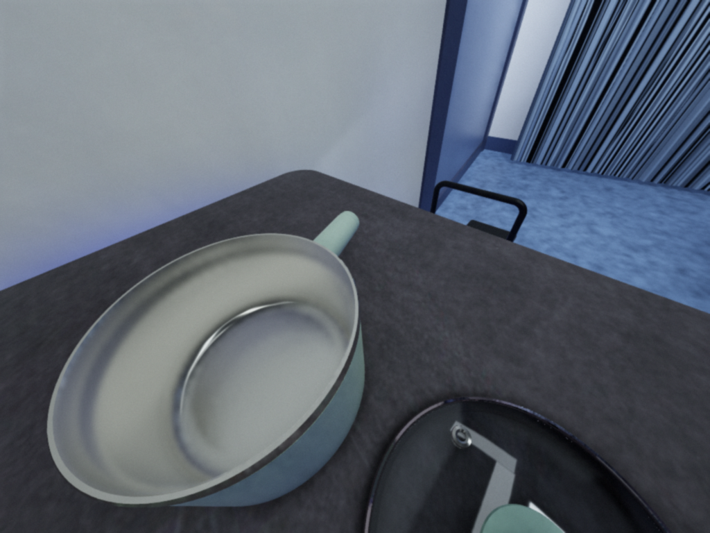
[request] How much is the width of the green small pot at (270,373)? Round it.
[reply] 16 centimeters.
